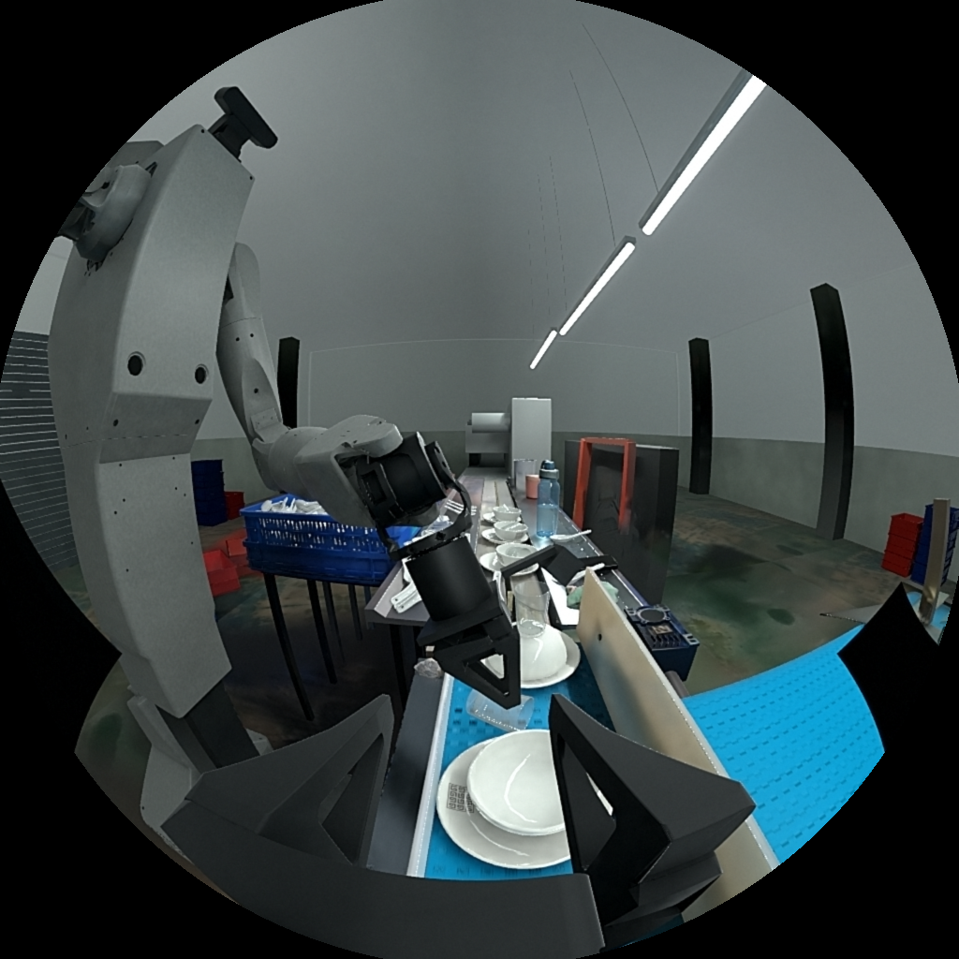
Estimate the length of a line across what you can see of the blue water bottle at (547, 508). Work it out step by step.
Actual size ~ 19.0 cm
Opposite edges: (546, 537), (549, 479)
Size in pixels = sqrt((549 - 546)**2 + (537 - 479)**2) = 58 px
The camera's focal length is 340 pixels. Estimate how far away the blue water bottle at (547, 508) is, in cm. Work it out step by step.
Distance from the camera = focal length * actual size / size in pixels = 340 * 19.0 / 58 = 111.4 cm
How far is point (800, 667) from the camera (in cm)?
29.0
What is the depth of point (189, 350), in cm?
31.1
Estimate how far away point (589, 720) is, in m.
0.072
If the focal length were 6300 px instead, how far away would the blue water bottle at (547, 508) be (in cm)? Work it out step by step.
Distance from the camera = focal length * actual size / size in pixels = 6300 * 19.0 / 58 = 2063.8 cm
